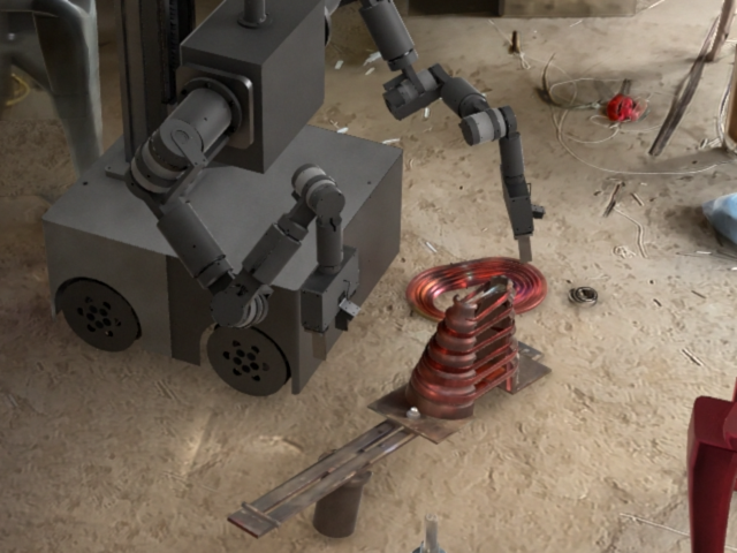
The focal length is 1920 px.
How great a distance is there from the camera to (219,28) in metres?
3.678

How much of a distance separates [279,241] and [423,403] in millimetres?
541

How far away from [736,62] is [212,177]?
1.349m

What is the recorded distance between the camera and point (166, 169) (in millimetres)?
3430

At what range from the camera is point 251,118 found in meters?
3.614

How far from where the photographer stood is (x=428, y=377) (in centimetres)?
371.1

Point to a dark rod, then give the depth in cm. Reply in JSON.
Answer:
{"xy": [679, 96], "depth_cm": 483.7}

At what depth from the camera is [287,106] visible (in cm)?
374.7

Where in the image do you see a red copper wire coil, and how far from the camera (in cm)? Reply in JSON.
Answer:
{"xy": [432, 278], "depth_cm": 422.4}

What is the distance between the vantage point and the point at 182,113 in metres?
3.525

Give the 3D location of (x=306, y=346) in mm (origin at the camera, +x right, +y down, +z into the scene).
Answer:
(-123, 139, 3821)

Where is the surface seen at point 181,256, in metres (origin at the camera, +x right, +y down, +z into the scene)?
(-0.339, -0.037, 3.474)

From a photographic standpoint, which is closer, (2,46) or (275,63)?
(275,63)

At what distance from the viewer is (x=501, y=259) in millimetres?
4285

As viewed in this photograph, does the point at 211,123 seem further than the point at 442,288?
No

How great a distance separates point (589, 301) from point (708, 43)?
1180mm

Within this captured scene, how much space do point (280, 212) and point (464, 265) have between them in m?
0.550

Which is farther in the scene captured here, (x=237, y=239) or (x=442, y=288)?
(x=442, y=288)

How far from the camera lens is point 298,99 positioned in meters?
3.795
